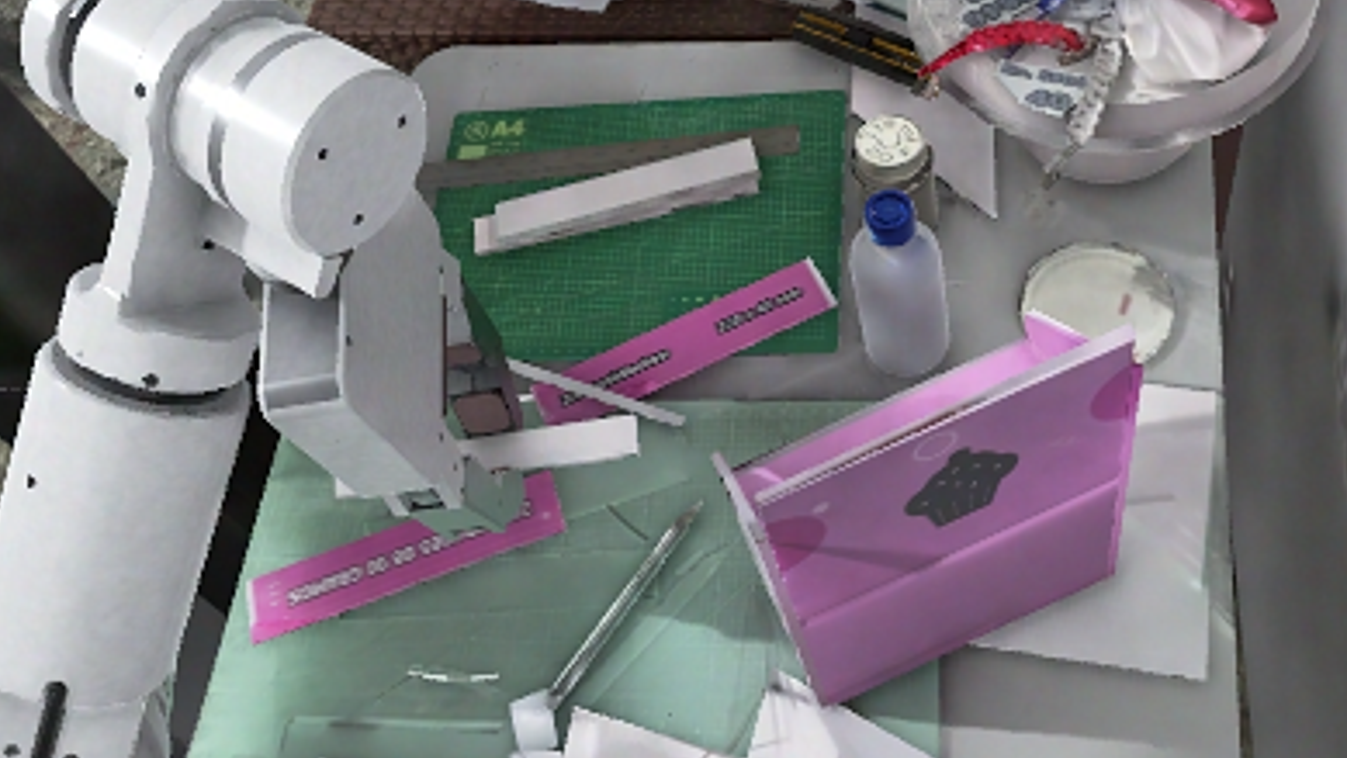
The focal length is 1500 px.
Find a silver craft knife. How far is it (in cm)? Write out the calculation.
Position in the image: (618, 607)
Endpoints: (547, 706), (698, 502)
Size in the image = sqrt((698 - 547)^2 + (706 - 502)^2) = 254 px
True size: about 15.3 cm
Depth = focal length * true size / size in the image = 1500 * 15.3 / 254 = 90.4 cm
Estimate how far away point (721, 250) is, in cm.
104.8
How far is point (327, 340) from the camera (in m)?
0.646
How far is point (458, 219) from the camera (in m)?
1.108
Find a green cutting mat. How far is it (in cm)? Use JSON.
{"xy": [618, 275], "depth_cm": 105.3}
